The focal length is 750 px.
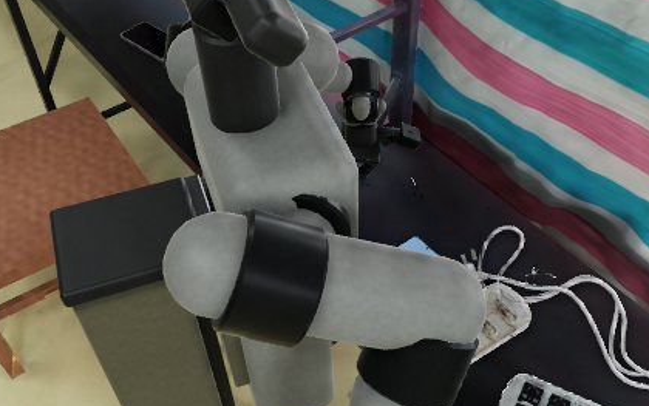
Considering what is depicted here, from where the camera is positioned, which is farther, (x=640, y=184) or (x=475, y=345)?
(x=640, y=184)

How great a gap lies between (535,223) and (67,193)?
3.679ft

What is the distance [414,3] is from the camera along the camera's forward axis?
1327 mm

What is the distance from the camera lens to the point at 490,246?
1.322m

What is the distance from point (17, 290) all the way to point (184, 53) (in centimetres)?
168.7

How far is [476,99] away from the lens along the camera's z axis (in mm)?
1291

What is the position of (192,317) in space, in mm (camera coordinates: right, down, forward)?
(-127, 110, 734)

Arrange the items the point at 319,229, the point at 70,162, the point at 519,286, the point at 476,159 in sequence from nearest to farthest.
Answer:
the point at 319,229 → the point at 519,286 → the point at 476,159 → the point at 70,162

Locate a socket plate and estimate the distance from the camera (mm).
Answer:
(538,399), 1107 mm

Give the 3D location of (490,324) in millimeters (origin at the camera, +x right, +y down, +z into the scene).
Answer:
(266, 195, 1180)

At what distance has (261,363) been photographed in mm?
773

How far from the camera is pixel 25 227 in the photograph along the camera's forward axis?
177.7cm

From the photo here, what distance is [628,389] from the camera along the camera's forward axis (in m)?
1.119

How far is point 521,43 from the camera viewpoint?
112.6 cm

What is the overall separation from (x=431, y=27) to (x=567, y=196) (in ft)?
1.296

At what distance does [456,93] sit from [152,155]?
1.485 m

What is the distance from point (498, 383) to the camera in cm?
113.8

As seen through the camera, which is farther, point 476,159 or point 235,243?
point 476,159
